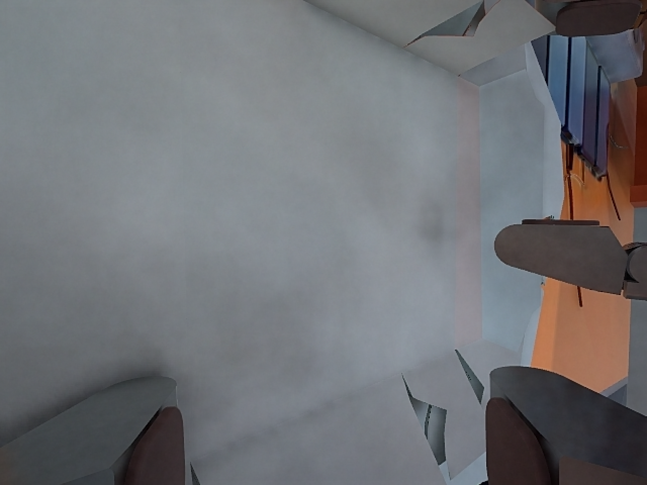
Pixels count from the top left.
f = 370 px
Query: From where this photo was taken, how far away is the point at column 50, row 222, in cm?
Result: ~10 centimetres.
Query: what is distance of the point at column 428, row 117 to the camera
(in cm)
Result: ~21 centimetres.
Query: depth of the point at column 488, row 15
(in cm)
Result: ~17 centimetres.
